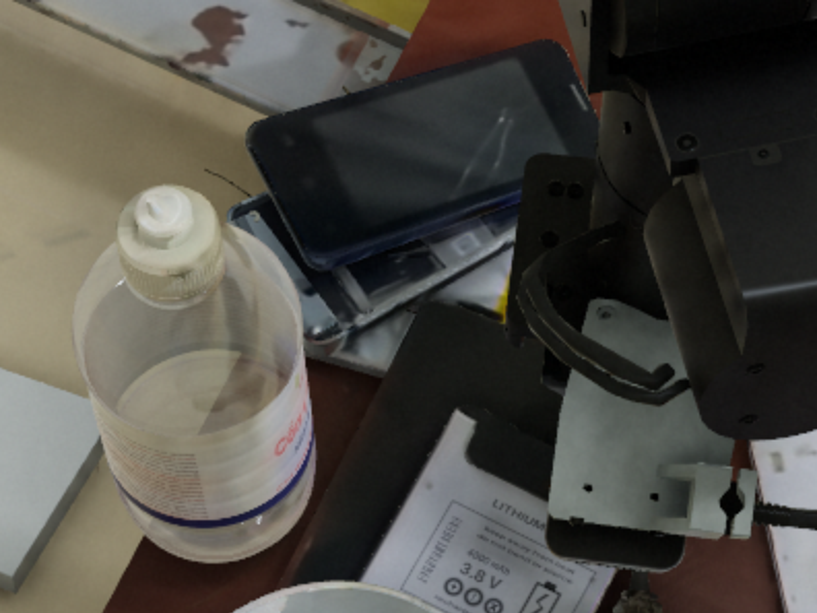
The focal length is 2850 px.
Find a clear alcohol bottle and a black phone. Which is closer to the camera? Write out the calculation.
Clear alcohol bottle: at (207, 378), depth ≈ 84.1 cm
Black phone: at (333, 170), depth ≈ 99.4 cm
Compare the depths: 84.1 < 99.4
Closer: clear alcohol bottle
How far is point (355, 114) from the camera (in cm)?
100.4
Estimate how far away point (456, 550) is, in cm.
94.8
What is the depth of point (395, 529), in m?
0.951
